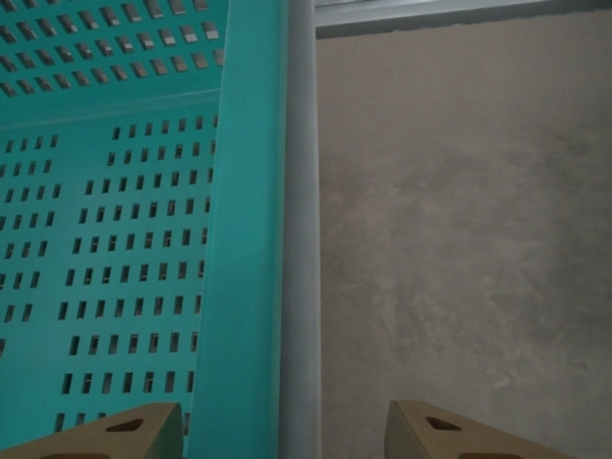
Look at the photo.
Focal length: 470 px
**Question:** The teal plastic basket at column 234, row 319 to the spot at column 29, row 364, how far?
**Answer:** 16.5 cm

**Question:** How far from the camera would you say the teal plastic basket at column 234, row 319 is?
**Answer:** 7.7 cm

**Question:** Tell me the distance between the camera and the spot at column 585, row 174.
**Answer:** 20.8 cm

**Question:** Where along the depth axis is the spot at column 149, row 428, counting from the camera?
**Answer:** 7.6 cm

